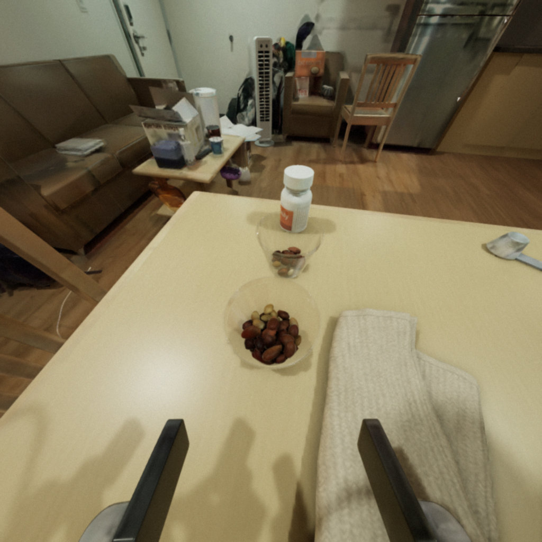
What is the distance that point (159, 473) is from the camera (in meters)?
0.073

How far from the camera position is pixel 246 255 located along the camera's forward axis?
1.019 feet

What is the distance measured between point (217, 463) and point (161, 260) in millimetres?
260

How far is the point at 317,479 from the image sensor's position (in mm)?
145

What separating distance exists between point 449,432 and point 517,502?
58mm

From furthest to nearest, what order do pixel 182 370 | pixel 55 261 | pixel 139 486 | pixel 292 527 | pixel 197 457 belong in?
pixel 55 261 > pixel 182 370 > pixel 197 457 > pixel 292 527 > pixel 139 486

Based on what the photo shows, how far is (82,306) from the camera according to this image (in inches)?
43.47

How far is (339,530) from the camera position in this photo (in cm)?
12.2

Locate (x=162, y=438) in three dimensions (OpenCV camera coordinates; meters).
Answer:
(-0.047, 0.073, 0.084)

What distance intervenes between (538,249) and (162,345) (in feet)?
1.957

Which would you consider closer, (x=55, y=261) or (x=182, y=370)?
(x=182, y=370)

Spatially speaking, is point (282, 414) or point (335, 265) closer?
point (282, 414)

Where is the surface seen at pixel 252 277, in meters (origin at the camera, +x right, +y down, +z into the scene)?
(-0.028, 0.009, 0.284)

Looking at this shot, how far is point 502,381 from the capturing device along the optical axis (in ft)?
0.662

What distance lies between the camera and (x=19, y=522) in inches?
5.59

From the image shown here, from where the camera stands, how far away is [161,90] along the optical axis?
1.285m

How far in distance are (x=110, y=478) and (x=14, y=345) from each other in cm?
142.3
